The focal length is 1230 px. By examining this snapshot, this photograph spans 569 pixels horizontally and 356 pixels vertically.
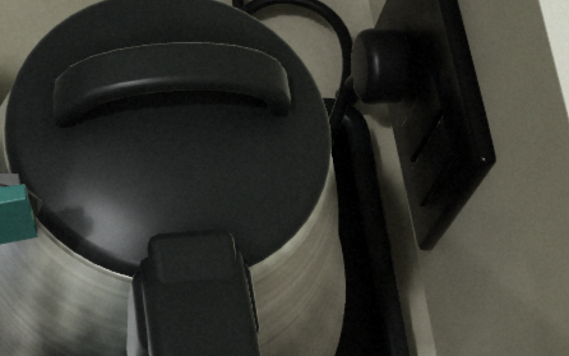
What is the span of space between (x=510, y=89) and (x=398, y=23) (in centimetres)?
11.6

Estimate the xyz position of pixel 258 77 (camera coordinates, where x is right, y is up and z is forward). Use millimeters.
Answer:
(-7, 28, 344)

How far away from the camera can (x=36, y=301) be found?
0.368 m

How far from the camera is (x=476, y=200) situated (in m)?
0.524

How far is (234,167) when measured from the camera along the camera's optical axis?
349 millimetres

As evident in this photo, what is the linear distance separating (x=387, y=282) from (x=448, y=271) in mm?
29

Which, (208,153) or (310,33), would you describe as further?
(310,33)

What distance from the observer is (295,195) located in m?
0.355

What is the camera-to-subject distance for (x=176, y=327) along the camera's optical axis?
32.3 centimetres

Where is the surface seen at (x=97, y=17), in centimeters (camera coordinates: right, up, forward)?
(-5.5, 4.7, 36.9)

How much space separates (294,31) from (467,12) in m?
0.147

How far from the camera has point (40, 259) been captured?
0.356 metres

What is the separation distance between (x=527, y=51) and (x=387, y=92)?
0.382 ft

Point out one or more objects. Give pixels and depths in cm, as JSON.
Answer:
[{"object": "silver steel electric kettle", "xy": [148, 319], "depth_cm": 32.8}]

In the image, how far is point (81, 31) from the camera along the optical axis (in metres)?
0.365

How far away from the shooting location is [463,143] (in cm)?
51.4

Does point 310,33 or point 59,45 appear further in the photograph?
point 310,33
